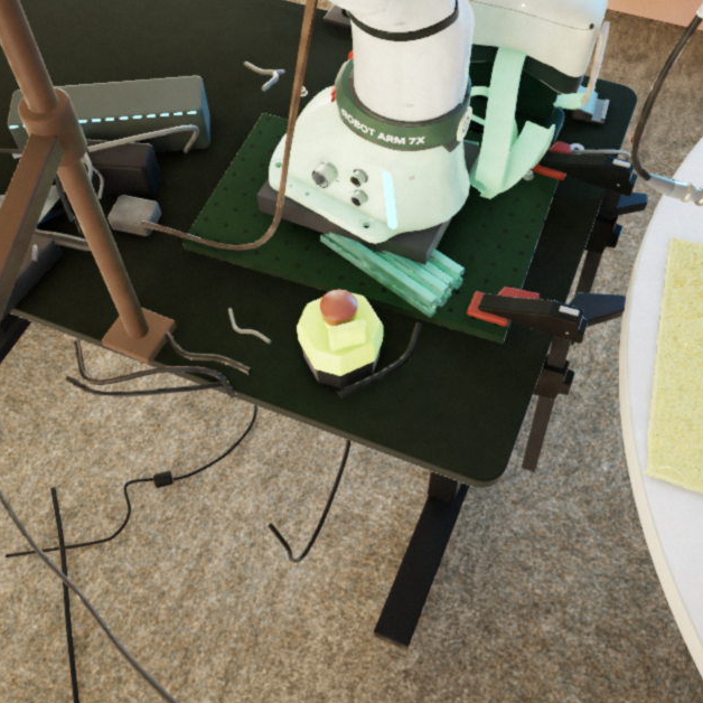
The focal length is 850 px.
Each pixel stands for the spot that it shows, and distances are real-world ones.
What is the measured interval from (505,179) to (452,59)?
219 millimetres

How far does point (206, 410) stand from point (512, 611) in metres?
0.70

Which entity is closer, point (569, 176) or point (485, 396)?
point (485, 396)

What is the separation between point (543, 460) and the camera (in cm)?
163.8

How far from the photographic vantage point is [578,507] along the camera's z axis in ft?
5.20

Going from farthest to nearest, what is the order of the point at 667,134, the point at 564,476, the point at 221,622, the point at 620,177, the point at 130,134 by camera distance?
1. the point at 667,134
2. the point at 564,476
3. the point at 221,622
4. the point at 130,134
5. the point at 620,177

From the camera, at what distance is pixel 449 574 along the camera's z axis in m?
1.52

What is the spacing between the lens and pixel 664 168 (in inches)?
80.32

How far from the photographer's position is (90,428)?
169.6 cm

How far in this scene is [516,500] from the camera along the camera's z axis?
1595 millimetres

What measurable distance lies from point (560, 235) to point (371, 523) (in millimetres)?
775

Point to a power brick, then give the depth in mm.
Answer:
(140, 211), 989 mm

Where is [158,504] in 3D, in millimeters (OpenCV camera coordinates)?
(-364, 288, 1607)

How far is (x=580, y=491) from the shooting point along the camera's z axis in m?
1.60

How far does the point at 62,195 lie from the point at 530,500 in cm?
102.1

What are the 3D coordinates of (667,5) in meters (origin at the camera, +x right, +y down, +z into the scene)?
(0.849, -0.930, 2.284)

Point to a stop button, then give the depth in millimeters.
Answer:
(355,335), 817 millimeters

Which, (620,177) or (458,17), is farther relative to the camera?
(620,177)

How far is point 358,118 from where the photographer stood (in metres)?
0.82
